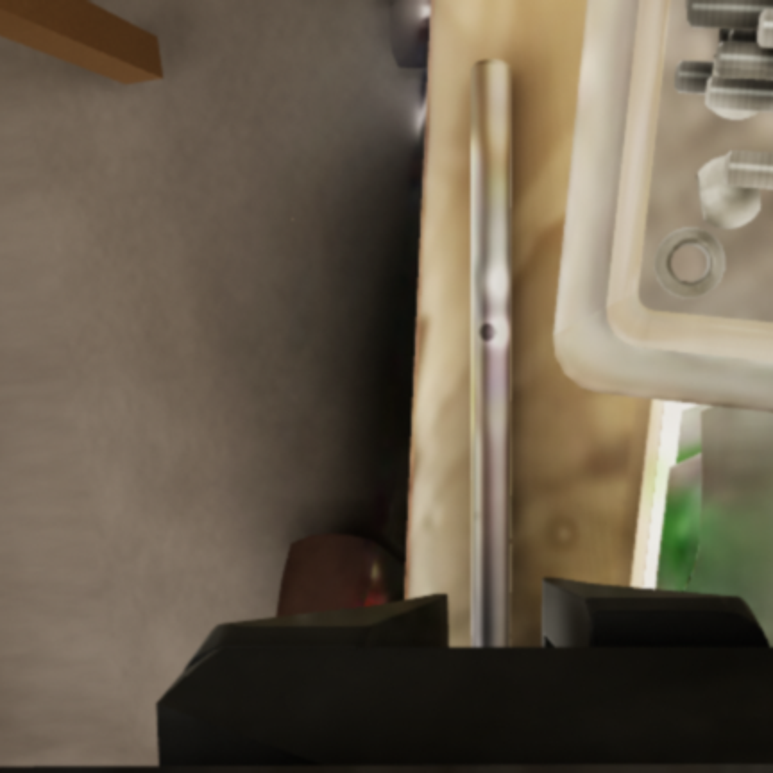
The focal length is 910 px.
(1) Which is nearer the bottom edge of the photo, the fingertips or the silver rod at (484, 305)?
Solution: the fingertips
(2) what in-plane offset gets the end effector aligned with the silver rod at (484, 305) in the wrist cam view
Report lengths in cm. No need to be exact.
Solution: left by 0 / up by 6
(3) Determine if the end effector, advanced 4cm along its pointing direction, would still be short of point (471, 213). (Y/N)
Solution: N
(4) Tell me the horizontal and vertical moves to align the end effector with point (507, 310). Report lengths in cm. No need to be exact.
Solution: right by 0 / up by 6
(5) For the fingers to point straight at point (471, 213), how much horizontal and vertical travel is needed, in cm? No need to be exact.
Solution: left by 0 / up by 8
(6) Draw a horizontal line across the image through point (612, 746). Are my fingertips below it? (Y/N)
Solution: N
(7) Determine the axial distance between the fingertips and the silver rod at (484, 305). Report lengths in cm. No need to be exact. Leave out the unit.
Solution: 1
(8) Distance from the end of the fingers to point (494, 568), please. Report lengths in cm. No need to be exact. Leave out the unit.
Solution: 1
